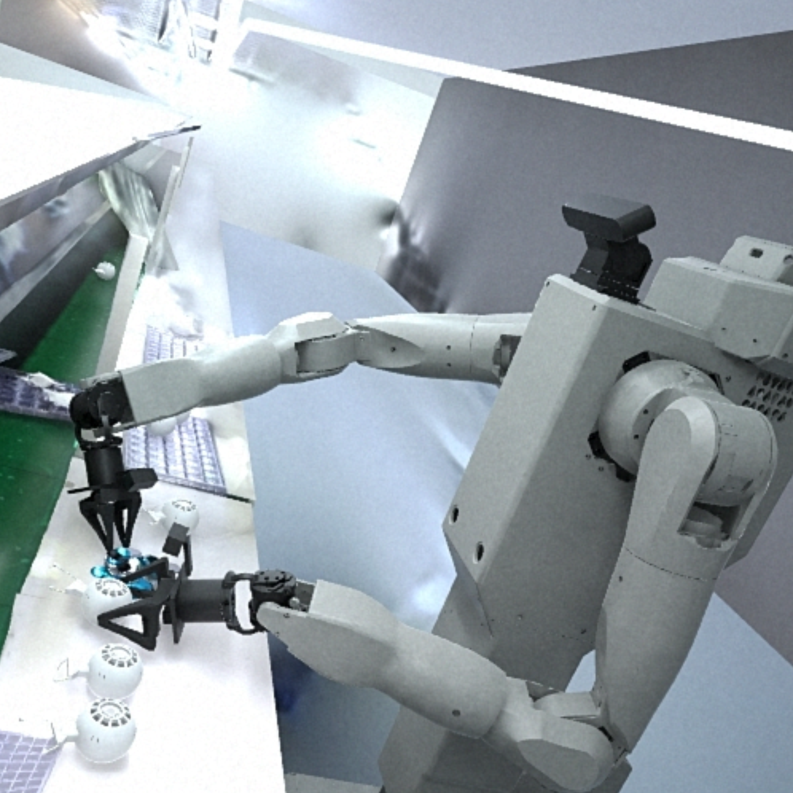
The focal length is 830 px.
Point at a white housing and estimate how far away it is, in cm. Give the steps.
Location: (96, 597)
Edges: (81, 608), (113, 578)
Span in the image = √((113 − 81)² + (608 − 578)²) = 44 px
Physical span ≈ 5.6 cm
Distance from the camera = focal length × physical span ÷ span in the image = 830 × 5.6 ÷ 44 = 105.6 cm
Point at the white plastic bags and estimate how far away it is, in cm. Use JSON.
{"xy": [180, 327], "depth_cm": 257.1}
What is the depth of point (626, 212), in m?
1.011
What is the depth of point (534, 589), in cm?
117.9
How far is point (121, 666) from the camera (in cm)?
96.9
